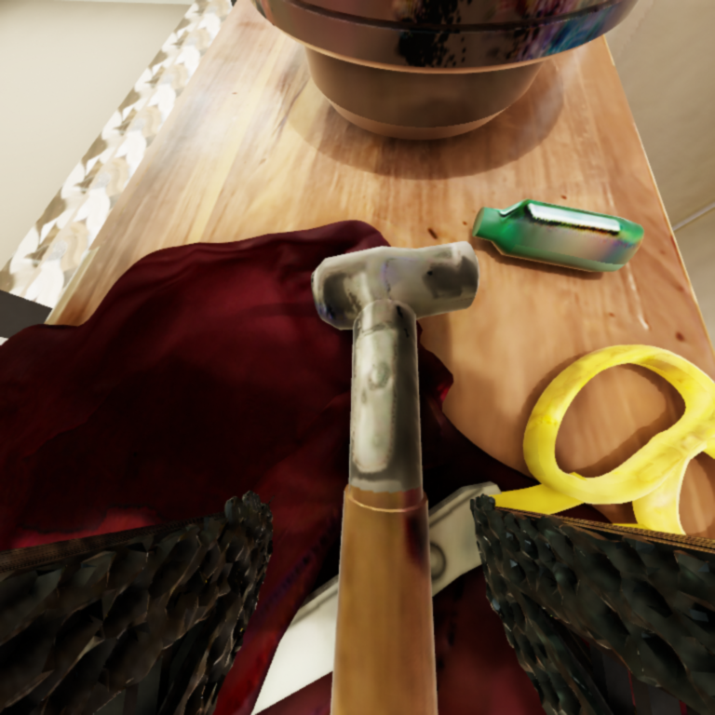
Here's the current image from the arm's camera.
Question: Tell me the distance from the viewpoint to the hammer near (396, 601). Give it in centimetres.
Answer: Somewhere near 5.0 cm.

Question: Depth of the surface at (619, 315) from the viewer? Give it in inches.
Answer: I'd estimate 4.2 in.

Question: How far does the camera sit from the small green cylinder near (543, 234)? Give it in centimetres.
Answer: Close to 9.8 cm.

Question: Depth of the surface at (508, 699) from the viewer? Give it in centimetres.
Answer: It's 6.3 cm away.

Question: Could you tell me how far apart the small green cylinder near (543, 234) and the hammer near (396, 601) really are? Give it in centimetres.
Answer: ~14.9 cm

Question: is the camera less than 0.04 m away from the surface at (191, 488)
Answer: no

